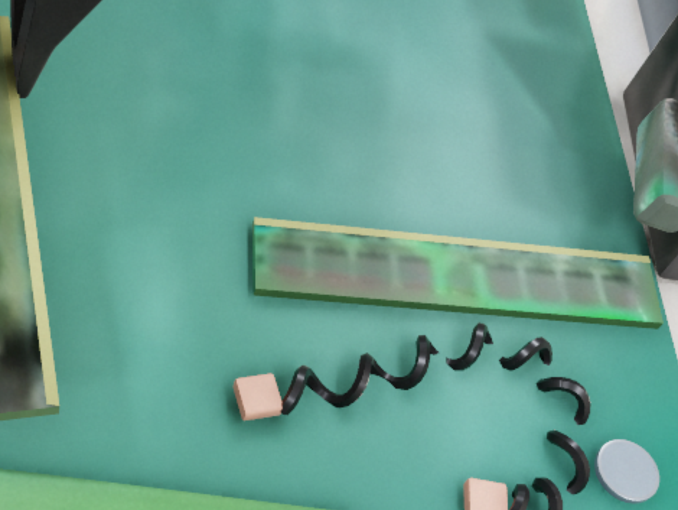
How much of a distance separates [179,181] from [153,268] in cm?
3.7

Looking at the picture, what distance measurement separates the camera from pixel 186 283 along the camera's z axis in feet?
1.07

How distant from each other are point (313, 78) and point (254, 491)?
0.17m

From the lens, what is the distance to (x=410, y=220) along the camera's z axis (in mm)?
364

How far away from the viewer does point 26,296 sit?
26.1 cm

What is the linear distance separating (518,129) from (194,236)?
0.459ft

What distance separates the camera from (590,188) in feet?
1.30

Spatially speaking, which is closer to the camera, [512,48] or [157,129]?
[157,129]

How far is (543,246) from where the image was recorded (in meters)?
0.37

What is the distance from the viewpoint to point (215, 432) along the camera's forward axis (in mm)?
298

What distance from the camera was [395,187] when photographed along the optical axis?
37.1cm

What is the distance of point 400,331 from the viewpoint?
1.099 feet

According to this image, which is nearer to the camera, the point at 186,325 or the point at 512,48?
the point at 186,325

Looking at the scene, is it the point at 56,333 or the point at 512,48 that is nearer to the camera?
the point at 56,333

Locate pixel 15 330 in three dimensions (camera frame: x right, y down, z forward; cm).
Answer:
(-7.9, 1.8, 25.5)

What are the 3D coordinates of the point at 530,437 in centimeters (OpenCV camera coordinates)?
(5.8, 5.5, 32.4)

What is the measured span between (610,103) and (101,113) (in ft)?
0.67
